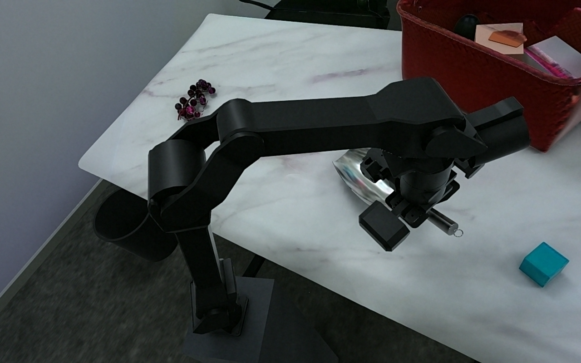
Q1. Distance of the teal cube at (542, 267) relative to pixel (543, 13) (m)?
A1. about 0.51 meters

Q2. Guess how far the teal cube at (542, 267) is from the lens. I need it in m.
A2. about 0.54 meters

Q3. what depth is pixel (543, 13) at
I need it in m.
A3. about 0.74 meters

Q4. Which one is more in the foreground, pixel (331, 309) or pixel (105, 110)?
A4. pixel (331, 309)

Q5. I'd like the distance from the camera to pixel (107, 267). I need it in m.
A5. about 1.70 meters

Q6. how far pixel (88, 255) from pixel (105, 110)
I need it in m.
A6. about 0.70 meters

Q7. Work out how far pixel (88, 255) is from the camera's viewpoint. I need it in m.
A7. about 1.77 meters

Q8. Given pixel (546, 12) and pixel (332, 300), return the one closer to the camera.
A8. pixel (546, 12)

